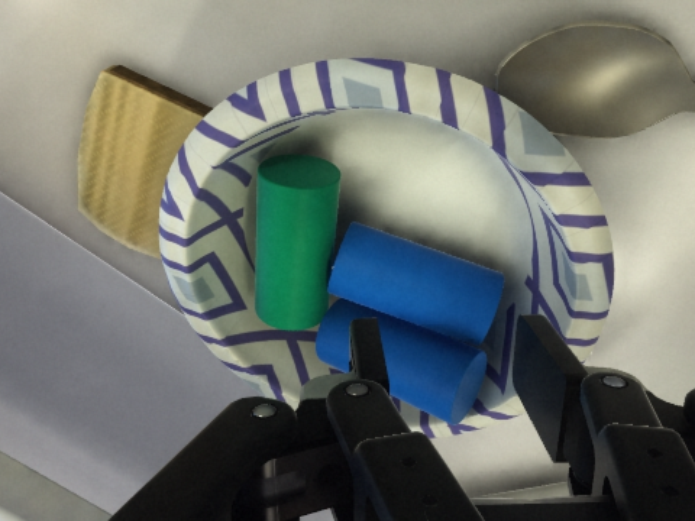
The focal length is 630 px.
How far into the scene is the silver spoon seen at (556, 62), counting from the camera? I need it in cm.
Somewhere near 18.6 centimeters.
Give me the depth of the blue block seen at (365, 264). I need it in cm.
The blue block seen at (365, 264) sits about 21.8 centimeters away.
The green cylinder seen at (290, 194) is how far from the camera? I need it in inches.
The green cylinder seen at (290, 194) sits about 8.0 inches away.
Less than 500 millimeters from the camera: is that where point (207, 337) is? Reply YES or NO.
YES
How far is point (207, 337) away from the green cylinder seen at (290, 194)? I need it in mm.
I'd say 70 millimeters.
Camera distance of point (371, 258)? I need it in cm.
It's 21.8 centimeters away.
